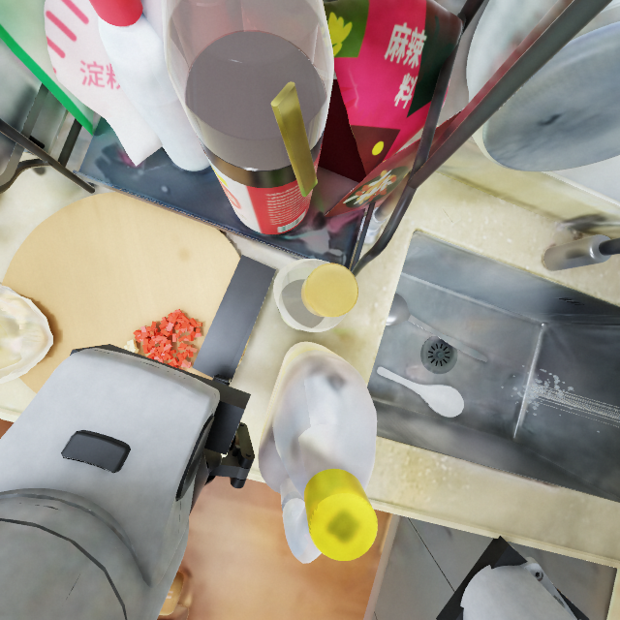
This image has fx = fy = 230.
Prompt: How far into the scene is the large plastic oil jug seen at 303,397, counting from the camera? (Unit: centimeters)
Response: 17.1

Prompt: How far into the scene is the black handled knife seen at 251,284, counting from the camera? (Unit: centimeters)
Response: 34.5

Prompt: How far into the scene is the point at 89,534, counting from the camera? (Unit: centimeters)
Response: 7.6

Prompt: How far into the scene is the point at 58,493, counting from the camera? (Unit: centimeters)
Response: 8.1

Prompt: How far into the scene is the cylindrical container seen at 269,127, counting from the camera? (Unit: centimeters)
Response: 14.0

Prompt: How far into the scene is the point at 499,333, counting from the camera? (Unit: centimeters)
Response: 66.9

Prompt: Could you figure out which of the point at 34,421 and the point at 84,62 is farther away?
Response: point at 84,62

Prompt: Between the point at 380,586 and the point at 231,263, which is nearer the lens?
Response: point at 231,263

